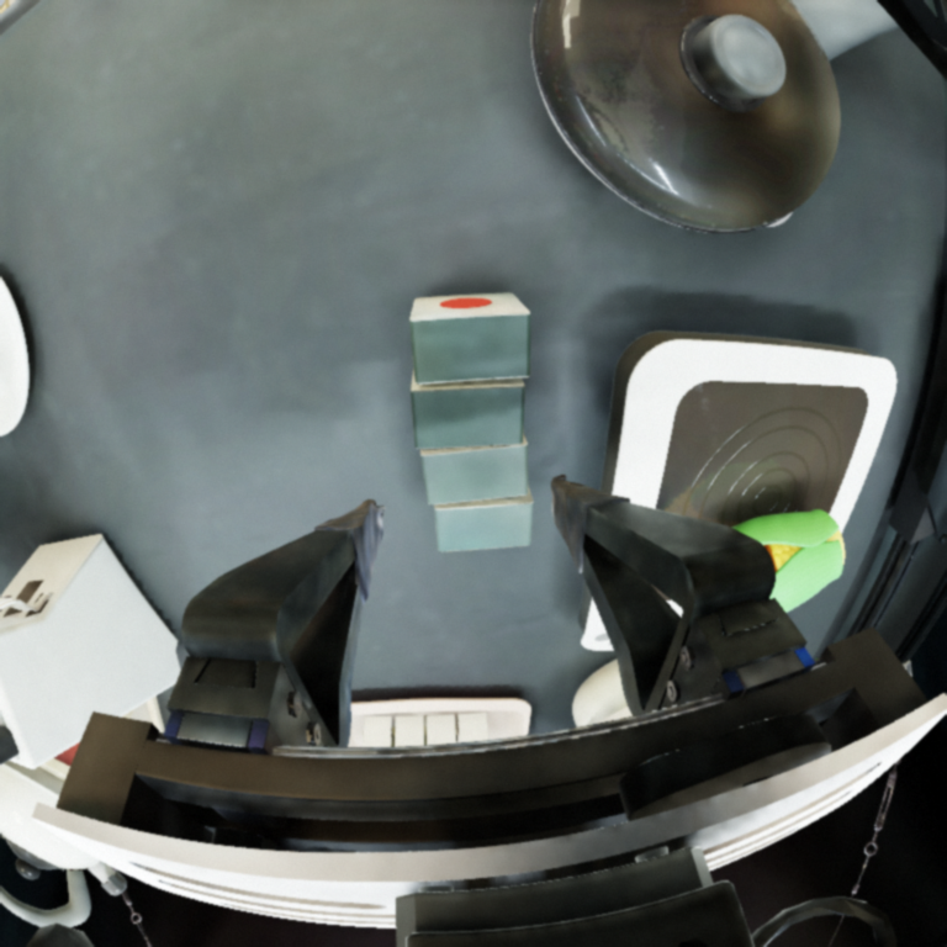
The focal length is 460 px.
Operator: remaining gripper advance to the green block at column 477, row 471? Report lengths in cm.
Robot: Moving straight along its axis, the tool tip reaches the level of the green block at column 477, row 471 after 1.1cm.
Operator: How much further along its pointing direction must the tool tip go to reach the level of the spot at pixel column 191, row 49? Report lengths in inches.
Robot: The along-axis distance from the fingertips to the spot at pixel column 191, row 49 works out to 1.9in.
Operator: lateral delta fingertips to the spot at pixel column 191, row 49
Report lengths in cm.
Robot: The left/right displacement of the spot at pixel column 191, row 49 relative to the tool tip is 9.8cm left.
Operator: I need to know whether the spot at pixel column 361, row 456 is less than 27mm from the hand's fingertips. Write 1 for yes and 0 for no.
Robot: 0
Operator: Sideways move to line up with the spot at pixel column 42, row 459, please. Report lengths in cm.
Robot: The off-center distance of the spot at pixel column 42, row 459 from the gripper centerline is 23.0cm left.
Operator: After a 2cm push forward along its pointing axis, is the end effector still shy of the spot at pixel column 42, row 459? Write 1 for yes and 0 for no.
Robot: 1
